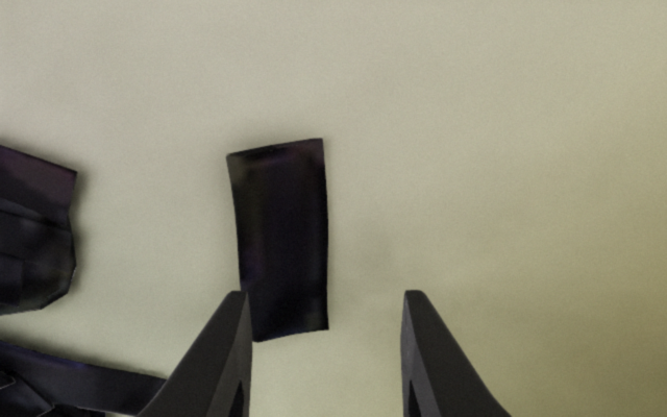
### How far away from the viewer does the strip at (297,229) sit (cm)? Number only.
12.8

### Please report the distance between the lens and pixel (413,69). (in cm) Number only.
10.9

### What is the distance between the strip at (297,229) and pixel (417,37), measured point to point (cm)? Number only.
4.1

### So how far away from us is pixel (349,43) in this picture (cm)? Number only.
10.7

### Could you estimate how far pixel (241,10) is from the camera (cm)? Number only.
10.3

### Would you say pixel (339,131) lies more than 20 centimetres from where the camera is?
no

